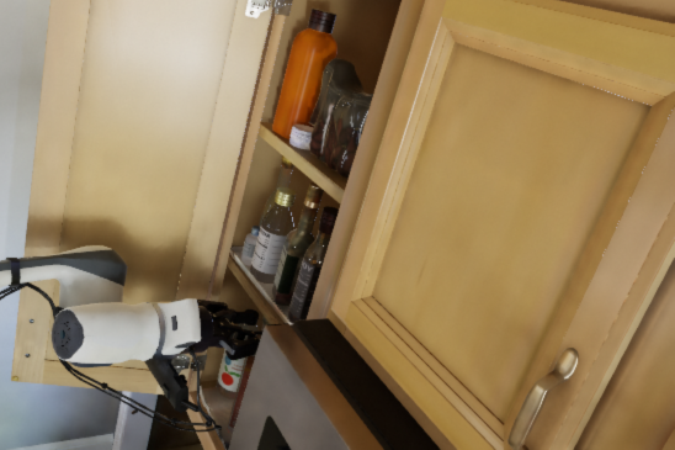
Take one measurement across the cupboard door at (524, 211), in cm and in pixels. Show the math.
Physical size ≈ 40.0 cm
Opposite edges: (453, 444), (587, 6)
Size in the image = sqrt((587 - 453)^2 + (444 - 6)^2) = 458 px
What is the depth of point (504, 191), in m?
0.554
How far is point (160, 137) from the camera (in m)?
1.018
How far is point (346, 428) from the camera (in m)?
0.627
